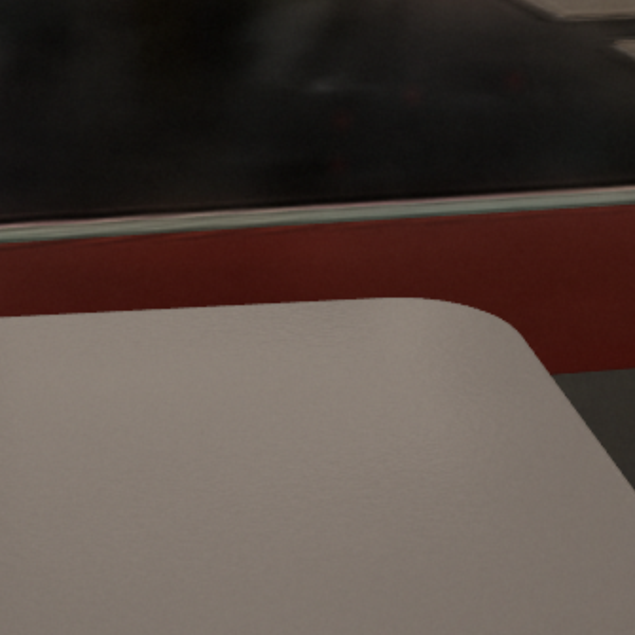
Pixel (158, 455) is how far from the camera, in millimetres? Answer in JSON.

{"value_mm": 404}

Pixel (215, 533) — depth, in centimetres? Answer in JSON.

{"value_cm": 36.6}

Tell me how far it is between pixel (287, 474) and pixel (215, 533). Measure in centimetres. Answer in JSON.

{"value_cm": 3.6}

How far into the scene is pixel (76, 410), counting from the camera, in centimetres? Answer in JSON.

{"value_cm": 43.0}

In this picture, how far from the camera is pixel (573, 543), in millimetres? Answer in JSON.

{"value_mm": 366}

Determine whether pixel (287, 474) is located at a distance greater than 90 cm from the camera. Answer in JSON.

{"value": false}

